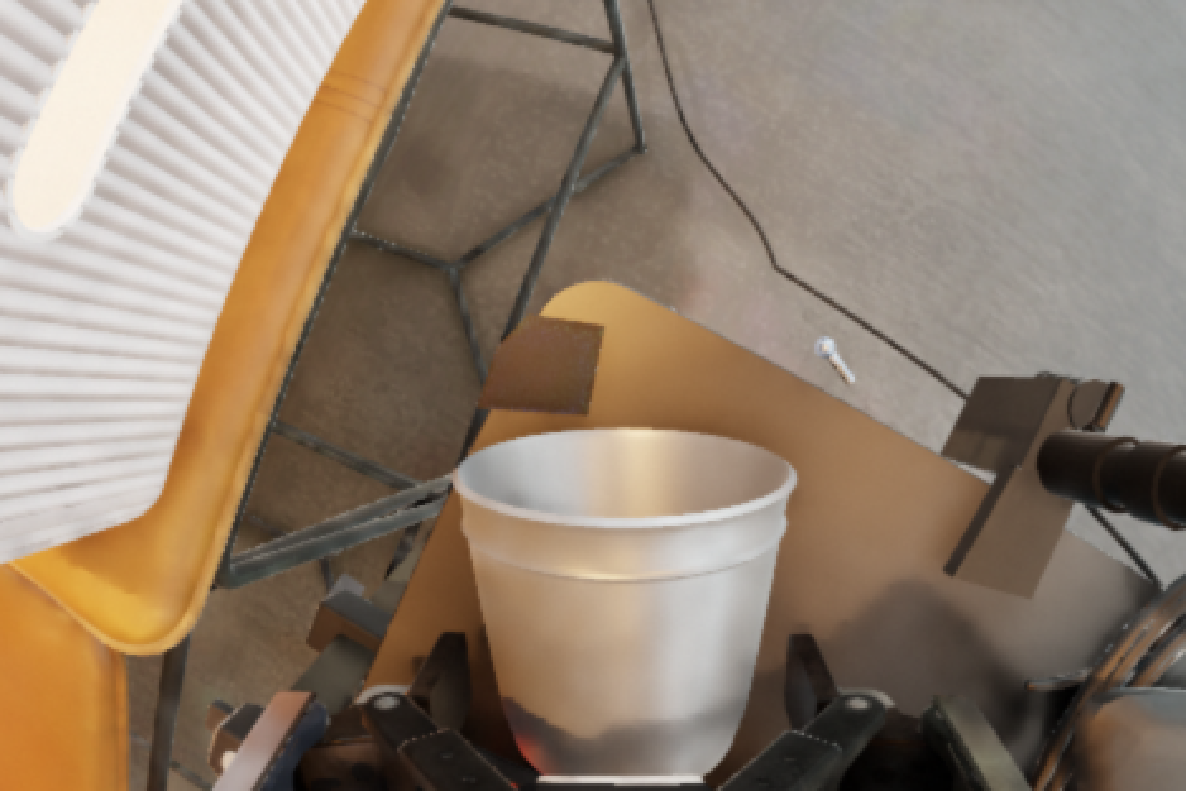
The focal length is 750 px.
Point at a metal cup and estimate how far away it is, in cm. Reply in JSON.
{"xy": [623, 567], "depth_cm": 13.7}
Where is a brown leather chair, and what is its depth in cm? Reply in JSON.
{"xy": [271, 319], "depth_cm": 25.0}
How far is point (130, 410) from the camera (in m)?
0.181
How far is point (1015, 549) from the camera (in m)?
0.204
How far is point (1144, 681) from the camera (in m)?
0.201
